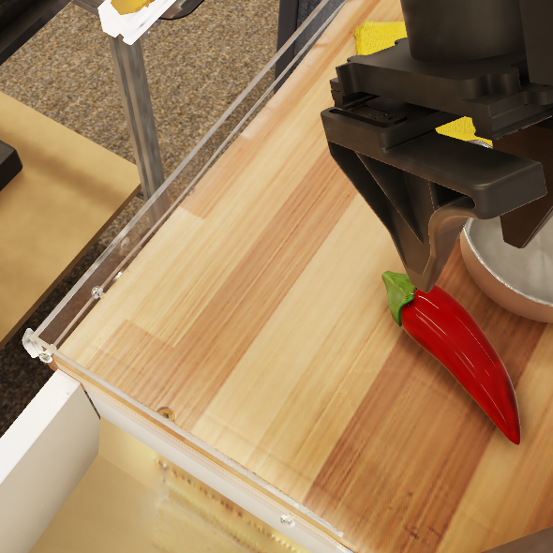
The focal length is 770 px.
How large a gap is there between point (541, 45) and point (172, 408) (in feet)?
0.818

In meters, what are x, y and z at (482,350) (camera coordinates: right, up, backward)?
(0.094, -0.034, -0.350)

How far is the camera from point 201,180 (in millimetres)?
421

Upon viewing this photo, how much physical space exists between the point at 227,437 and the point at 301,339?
0.060 meters

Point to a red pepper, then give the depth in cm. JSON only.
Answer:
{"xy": [455, 336], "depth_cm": 35.2}

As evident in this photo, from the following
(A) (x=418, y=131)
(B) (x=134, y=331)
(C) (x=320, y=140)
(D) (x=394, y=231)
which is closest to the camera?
(A) (x=418, y=131)

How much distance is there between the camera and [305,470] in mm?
346

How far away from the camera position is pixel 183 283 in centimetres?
39.0

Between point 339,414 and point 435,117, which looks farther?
point 339,414

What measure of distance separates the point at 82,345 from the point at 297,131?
171 millimetres

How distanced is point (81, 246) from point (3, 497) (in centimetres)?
47.5

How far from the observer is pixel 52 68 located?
116.0 cm

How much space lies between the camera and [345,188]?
421mm

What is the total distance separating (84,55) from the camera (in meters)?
1.174

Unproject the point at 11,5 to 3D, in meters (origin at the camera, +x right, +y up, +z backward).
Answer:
(-0.156, 0.160, -0.454)

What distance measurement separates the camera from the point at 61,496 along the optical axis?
0.432m

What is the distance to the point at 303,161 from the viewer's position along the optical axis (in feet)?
1.407

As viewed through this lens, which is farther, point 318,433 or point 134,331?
point 134,331
